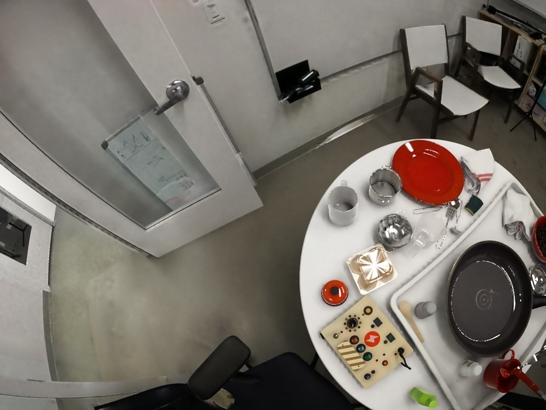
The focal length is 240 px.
> Report the depth difference of the red plate at (431, 183) with respect to the wooden busy board at (365, 322). I need it in millimeters.
~145 millimetres
> Report the depth difference of the armchair at (436, 50) with respect to the small white shaker at (470, 369). I need it in millimeters.
~883 millimetres
> Report the depth difference of the black frying pan at (489, 289) with respect to point (411, 405). I need it in millimeters.
~65 millimetres
> Please tell me the depth of point (319, 227) as seen from the camera. I need it in millimeters.
~697 millimetres
> Distance of point (153, 230) from the lens? I need it in millimeters.
~1392 millimetres
> Estimate depth: the clear plastic cup at (434, 230). I need it in millimeters.
~572 millimetres
> Estimate the distance between the camera and point (321, 372). I need it in millimeters.
~1062 millimetres
